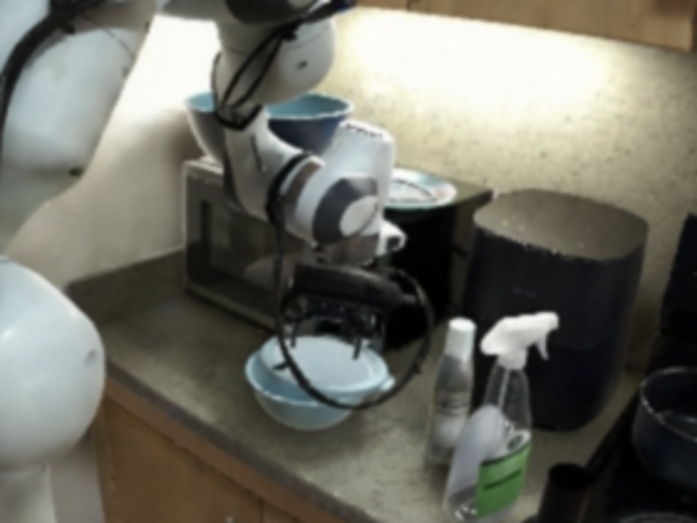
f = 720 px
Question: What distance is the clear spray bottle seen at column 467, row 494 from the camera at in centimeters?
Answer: 81.9 cm

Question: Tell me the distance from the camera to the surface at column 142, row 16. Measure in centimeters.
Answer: 40.3 cm

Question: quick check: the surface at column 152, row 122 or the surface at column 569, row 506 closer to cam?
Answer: the surface at column 569, row 506

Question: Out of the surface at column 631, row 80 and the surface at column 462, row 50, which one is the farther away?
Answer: the surface at column 462, row 50

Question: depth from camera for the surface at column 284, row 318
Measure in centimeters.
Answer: 100.4 cm

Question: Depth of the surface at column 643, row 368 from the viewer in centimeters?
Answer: 121.3 cm

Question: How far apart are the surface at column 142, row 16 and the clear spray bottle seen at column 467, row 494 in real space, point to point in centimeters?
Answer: 65.2 cm

